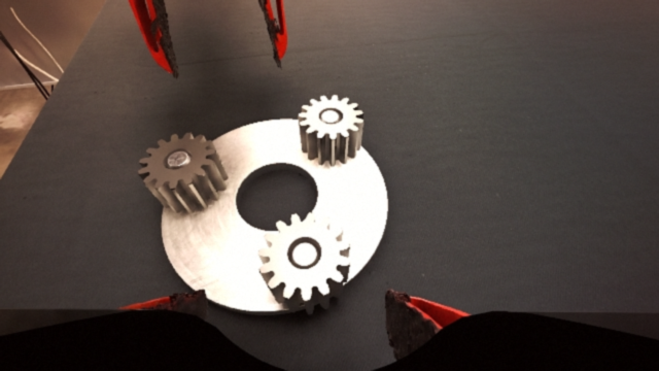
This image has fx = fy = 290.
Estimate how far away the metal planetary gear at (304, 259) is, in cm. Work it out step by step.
Actual size ≈ 4.2 cm
Edge pixels: (302, 221), (307, 313)
Size in the image = √((307 - 302)² + (313 - 221)²) = 92 px
Depth = focal length · actual size / size in the image = 290 · 4.2 / 92 = 13.2 cm
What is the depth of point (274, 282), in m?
0.123
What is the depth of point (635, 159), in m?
0.208
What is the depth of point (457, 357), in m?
0.015
